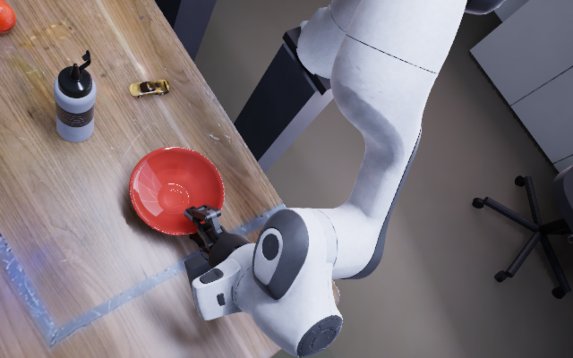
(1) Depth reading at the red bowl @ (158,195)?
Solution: 852 mm
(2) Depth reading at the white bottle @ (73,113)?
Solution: 738 mm
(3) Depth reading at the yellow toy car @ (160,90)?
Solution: 923 mm
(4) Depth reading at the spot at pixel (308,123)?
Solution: 1371 mm
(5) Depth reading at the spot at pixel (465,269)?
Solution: 2186 mm
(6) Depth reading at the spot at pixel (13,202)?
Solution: 761 mm
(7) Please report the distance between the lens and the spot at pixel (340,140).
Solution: 2184 mm
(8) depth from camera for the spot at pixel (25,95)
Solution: 832 mm
